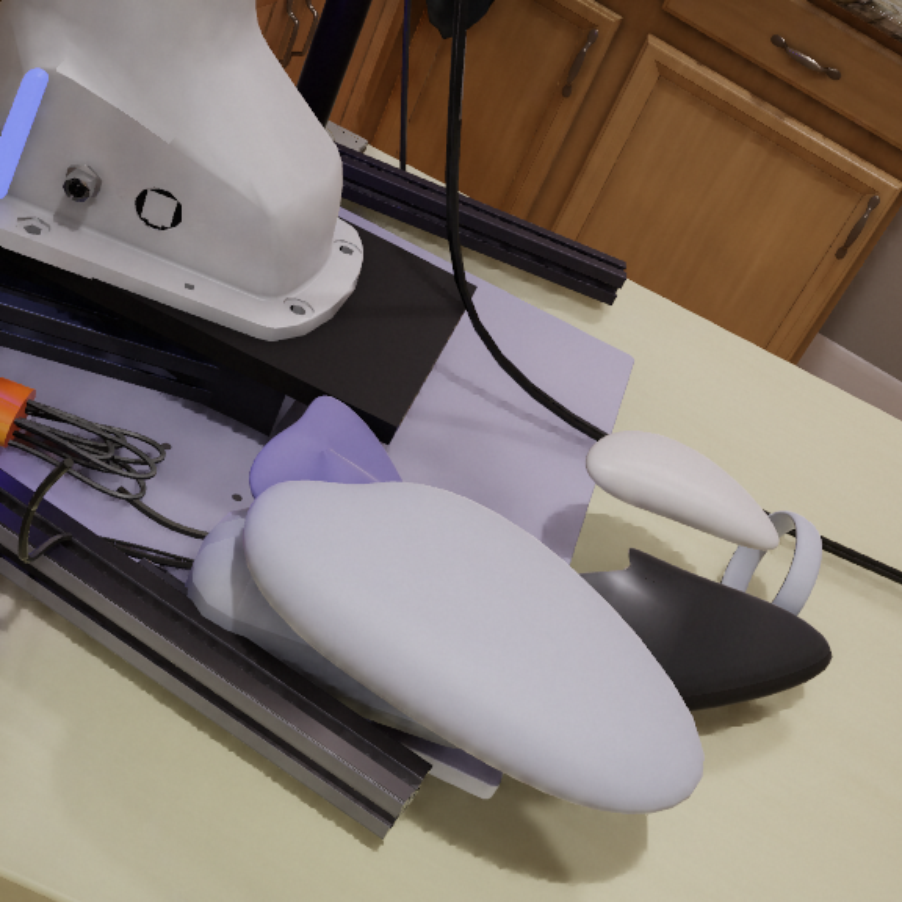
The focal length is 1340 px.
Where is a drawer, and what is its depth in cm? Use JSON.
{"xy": [851, 80], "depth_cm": 212.9}
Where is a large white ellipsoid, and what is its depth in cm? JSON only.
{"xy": [467, 591], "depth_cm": 56.1}
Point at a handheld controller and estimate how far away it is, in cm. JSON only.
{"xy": [620, 462], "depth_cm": 70.3}
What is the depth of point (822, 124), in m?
2.193
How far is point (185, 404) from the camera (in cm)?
71.4
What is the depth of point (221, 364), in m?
0.705
